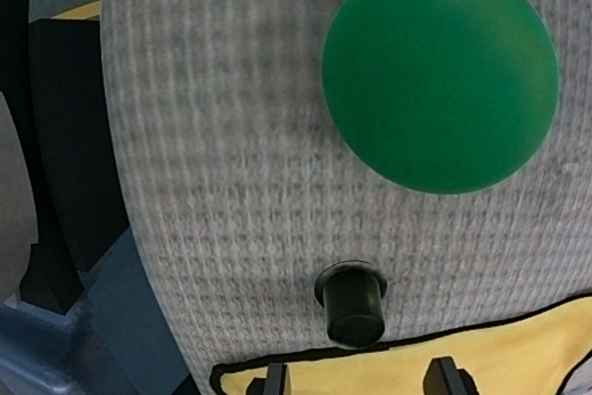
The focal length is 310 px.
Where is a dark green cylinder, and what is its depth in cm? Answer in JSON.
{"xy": [350, 303], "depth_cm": 11.6}
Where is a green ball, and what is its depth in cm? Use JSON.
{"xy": [469, 118], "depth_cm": 4.8}
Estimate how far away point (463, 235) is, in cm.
12.8
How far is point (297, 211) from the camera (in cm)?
12.1
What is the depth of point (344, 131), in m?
0.069
